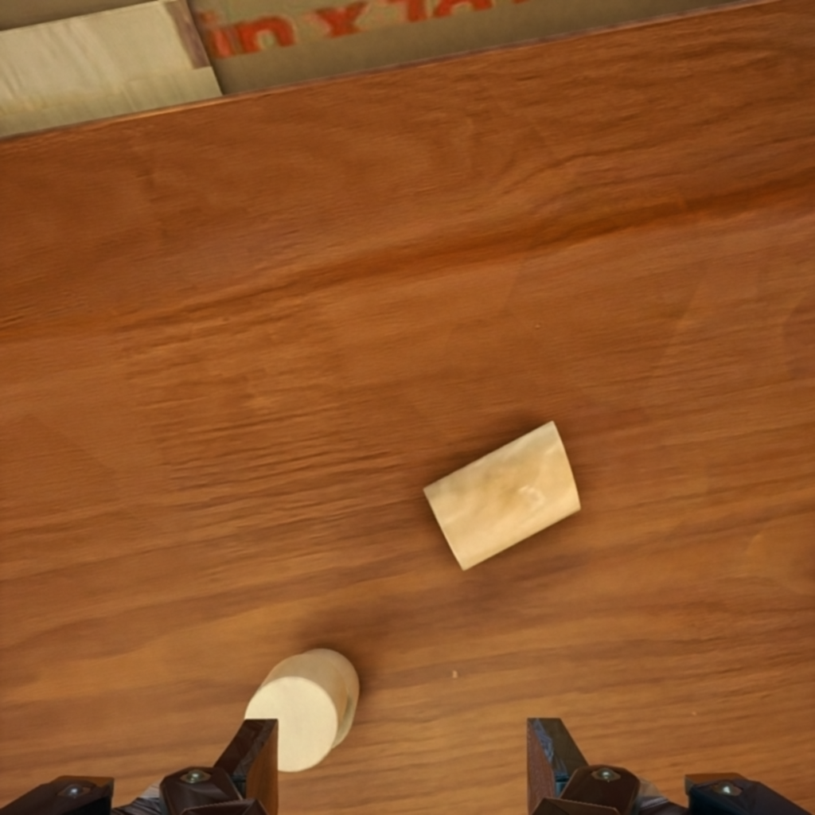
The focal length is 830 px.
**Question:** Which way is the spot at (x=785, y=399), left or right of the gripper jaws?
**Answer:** The spot at (x=785, y=399)? right.

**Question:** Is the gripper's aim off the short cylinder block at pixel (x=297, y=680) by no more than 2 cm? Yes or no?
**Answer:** No

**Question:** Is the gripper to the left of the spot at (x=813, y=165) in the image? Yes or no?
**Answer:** Yes

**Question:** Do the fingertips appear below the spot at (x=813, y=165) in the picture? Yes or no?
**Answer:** Yes.

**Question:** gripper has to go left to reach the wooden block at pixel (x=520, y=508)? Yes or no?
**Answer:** No

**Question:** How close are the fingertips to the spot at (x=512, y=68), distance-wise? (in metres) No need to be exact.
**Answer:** Distance is 0.25 m.

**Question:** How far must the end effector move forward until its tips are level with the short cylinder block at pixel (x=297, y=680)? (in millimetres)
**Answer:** 62 mm forward.

